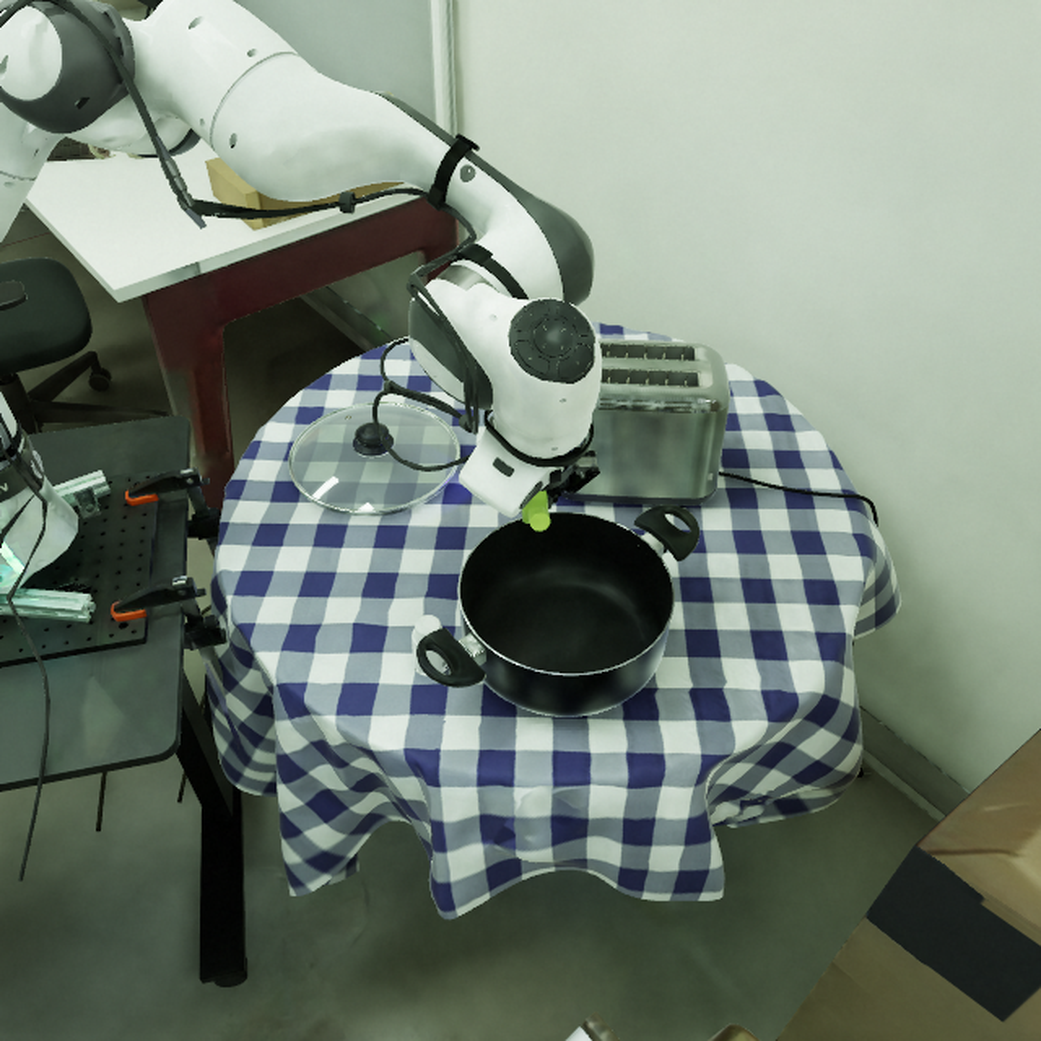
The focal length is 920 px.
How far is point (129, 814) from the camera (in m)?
1.742
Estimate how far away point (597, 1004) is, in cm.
151.2
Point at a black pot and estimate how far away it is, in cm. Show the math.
Pixel: (537, 636)
Opposite edges: (463, 565), (668, 628)
Size in the image = sqrt((668 - 463)^2 + (628 - 565)^2) = 214 px
Actual size: about 25.2 cm
Distance = focal length * actual size / size in the image = 920 * 25.2 / 214 = 108.3 cm
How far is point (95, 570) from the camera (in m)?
1.164
